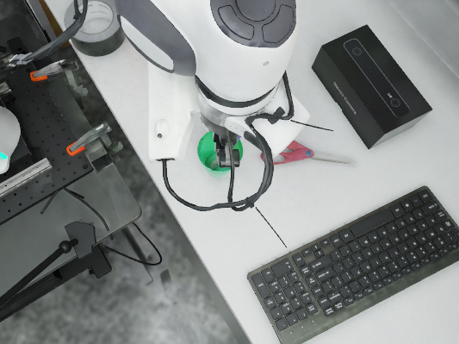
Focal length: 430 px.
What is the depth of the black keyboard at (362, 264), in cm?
75.1
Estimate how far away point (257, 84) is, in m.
0.377
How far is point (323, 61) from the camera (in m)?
0.818
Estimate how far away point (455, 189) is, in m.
0.786
